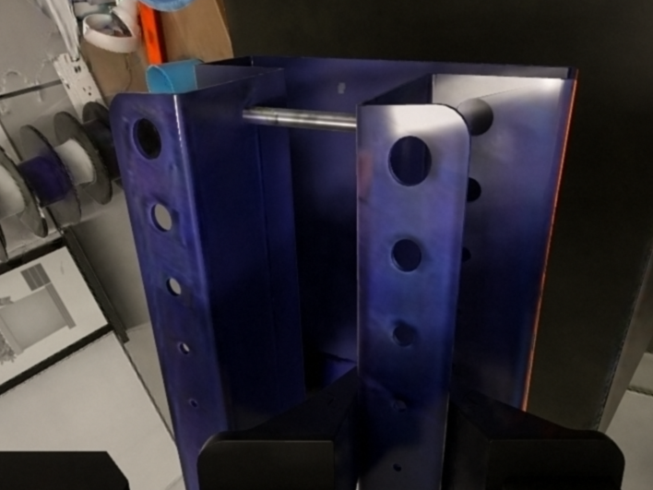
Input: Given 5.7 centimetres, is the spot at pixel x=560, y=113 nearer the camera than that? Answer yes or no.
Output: No
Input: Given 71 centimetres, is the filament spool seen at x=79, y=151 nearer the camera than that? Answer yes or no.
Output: No
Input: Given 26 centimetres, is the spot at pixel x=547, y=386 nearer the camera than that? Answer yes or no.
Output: No
